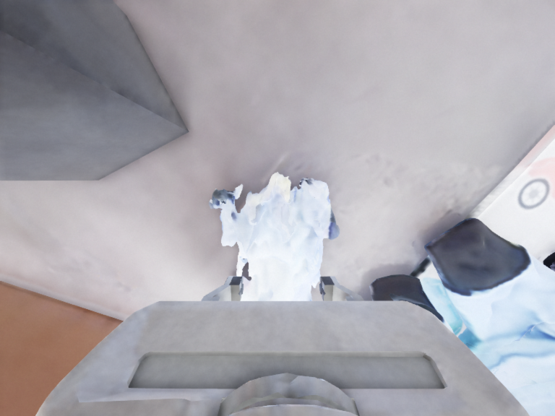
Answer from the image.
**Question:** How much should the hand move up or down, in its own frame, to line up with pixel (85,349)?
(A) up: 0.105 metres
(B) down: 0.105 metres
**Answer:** B

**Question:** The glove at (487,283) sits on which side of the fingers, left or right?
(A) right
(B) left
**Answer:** A

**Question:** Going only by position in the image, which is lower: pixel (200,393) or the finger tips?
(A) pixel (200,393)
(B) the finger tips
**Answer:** A

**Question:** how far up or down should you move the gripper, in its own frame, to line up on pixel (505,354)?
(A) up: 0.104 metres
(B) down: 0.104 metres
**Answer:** B

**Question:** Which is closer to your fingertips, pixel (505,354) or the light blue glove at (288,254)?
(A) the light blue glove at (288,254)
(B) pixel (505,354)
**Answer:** A

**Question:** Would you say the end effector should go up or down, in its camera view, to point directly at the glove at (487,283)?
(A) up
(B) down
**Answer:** B

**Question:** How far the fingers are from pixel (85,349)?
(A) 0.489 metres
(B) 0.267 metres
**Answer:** B

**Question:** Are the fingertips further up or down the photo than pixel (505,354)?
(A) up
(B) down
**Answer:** A

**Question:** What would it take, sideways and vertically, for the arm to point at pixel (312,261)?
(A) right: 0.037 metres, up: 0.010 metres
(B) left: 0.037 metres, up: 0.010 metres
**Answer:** A

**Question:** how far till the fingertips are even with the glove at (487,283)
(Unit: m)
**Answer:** 0.013 metres.

